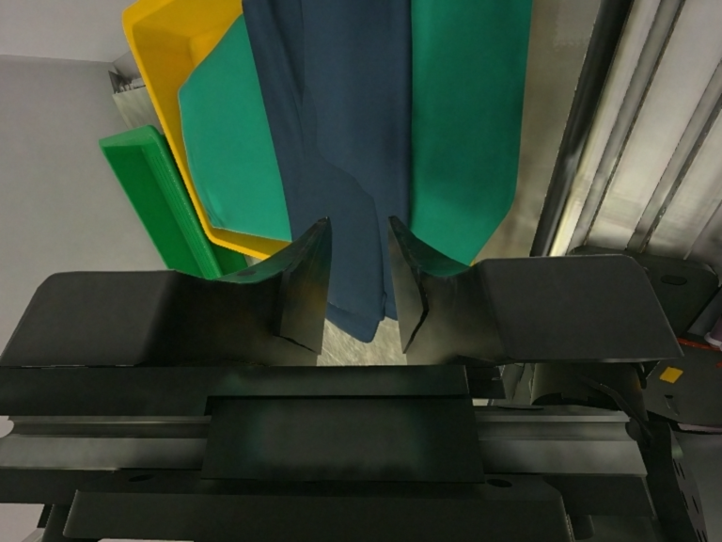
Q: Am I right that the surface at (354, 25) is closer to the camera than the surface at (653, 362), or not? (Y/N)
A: Y
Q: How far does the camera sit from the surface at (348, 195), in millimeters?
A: 196
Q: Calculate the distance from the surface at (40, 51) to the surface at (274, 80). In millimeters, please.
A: 511
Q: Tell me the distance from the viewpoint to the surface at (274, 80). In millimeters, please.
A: 188
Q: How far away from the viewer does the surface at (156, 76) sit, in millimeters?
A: 293
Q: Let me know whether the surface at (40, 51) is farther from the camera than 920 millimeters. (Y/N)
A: N
